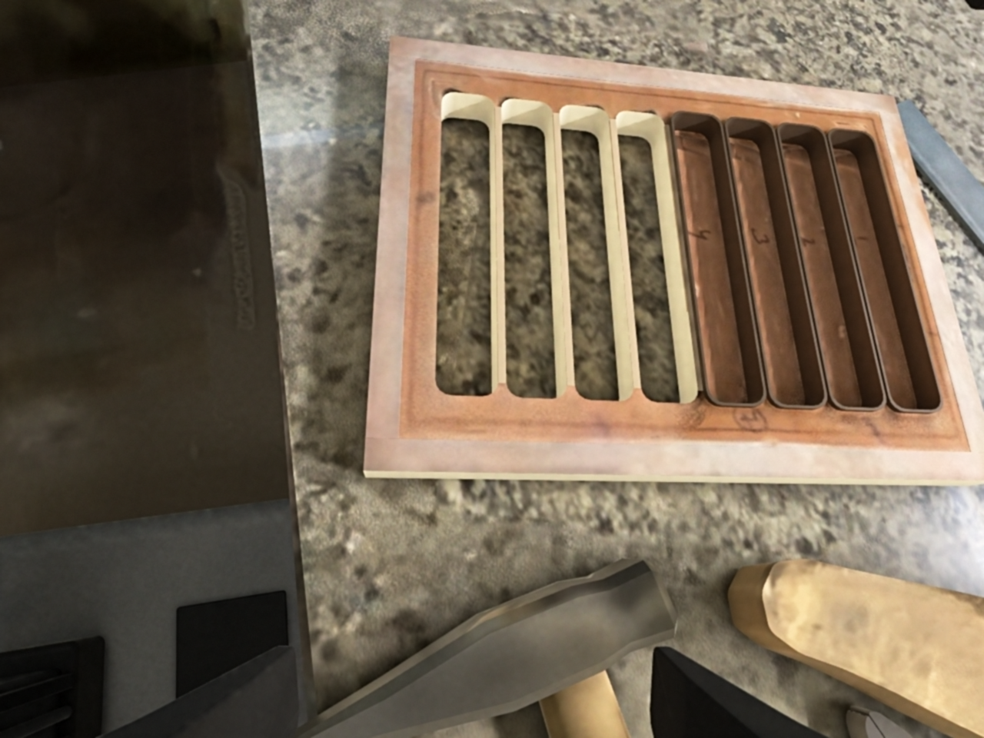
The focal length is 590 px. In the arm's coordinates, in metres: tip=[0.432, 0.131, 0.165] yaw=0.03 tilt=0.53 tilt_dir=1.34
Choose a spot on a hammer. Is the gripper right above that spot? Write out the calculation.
Hammer: pixel (590, 629)
Where the gripper would land: (437, 629)
Error right in the picture ≈ 0.042 m
Error up in the picture ≈ 0.002 m
Picture right, in the arm's axes = (cos(yaw), sin(yaw)) = (cos(0.03), sin(0.03)) = (1.000, 0.030)
Picture up, in the arm's axes = (-sin(yaw), cos(yaw)) = (-0.030, 1.000)
Move = error right * picture right + error up * picture up = 0.042 * (1.000, 0.030) + 0.002 * (-0.030, 1.000) = (0.042, 0.003) m
Goal = tip + move = (0.432, 0.131) + (0.042, 0.003) = (0.474, 0.134) m
Length of the move = sqrt(0.042^2 + 0.003^2) = 0.042 m
Lined up (within 0.02 m)? 0.042 >= 0.02, so no
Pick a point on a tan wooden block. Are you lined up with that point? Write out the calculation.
Tan wooden block: pixel (942, 629)
Where the gripper would land: (437, 629)
Error right in the picture ≈ 0.158 m
Error up in the picture ≈ -0.001 m
Picture right, in the arm's axes = (cos(yaw), sin(yaw)) = (cos(0.03), sin(0.03)) = (1.000, 0.030)
Picture up, in the arm's axes = (-sin(yaw), cos(yaw)) = (-0.030, 1.000)
Move = error right * picture right + error up * picture up = 0.158 * (1.000, 0.030) + (-0.001) * (-0.030, 1.000) = (0.158, 0.004) m
Goal = tip + move = (0.432, 0.131) + (0.158, 0.004) = (0.590, 0.135) m
Length of the move = sqrt(0.158^2 + 0.004^2) = 0.158 m
Lined up (within 0.02 m)? 0.158 >= 0.02, so no
